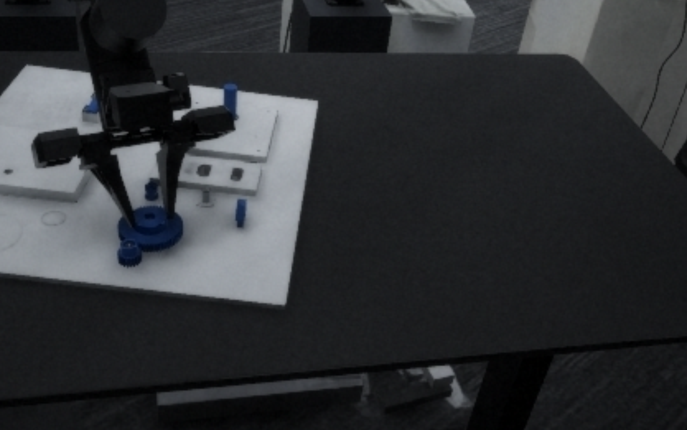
Could you estimate how far the large blue gear at (165, 229) is from the camera?
1: 201.6cm 2: 47.3cm 3: 124.3cm 4: 76.6cm
Answer:
4
In this picture, how far from the camera is pixel (485, 200)?
1: 41.7cm 2: 90.0cm 3: 19.3cm 4: 8.9cm
Answer:
2
What distance separates the large blue gear at (165, 229) from pixel (485, 200)?
1: 10.1cm 2: 36.6cm 3: 19.3cm 4: 69.6cm
Answer:
2
Which of these is closer to the viewer: pixel (313, 71) or pixel (180, 353)?
1: pixel (313, 71) 2: pixel (180, 353)
Answer:
2
How far off is pixel (289, 211) from whoever took this picture?
1: 83.3cm 2: 121.3cm
Answer:
1
How far away does pixel (318, 175) sit from the point where this was shot?
1: 47.7cm 2: 90.3cm 3: 170.8cm
Answer:
2
Which of pixel (585, 76) and pixel (160, 239) is the camera farther from?
1: pixel (160, 239) 2: pixel (585, 76)
Answer:
2
